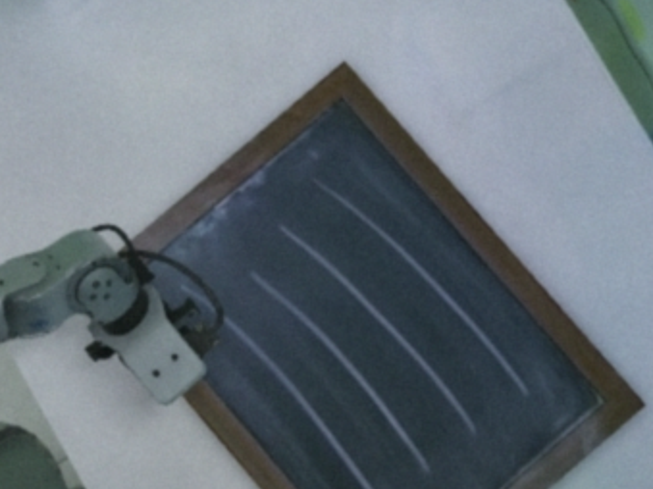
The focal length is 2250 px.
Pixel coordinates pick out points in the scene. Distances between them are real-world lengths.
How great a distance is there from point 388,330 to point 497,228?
0.132m

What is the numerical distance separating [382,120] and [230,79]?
140 mm

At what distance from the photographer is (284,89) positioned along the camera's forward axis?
199.5cm

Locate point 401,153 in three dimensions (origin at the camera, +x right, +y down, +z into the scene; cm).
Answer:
(6.6, -8.0, 197.9)

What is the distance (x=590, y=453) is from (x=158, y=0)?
55.1cm

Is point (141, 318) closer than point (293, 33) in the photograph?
Yes

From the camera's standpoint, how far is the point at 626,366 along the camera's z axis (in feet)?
6.420

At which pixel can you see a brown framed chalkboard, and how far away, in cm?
[353, 432], 195.2 cm

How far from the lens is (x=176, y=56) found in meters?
2.001

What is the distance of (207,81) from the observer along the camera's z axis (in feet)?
6.554

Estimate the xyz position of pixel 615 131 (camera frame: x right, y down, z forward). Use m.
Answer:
(0.254, -0.099, 1.983)

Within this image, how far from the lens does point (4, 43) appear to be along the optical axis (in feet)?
6.584

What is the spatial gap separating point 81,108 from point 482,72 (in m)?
0.357

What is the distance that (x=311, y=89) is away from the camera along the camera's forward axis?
1988 mm

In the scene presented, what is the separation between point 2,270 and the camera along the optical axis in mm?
1782

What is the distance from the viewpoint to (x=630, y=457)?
1.947 metres

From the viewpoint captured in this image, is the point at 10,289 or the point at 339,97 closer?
the point at 10,289

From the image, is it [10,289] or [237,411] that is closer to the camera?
[10,289]
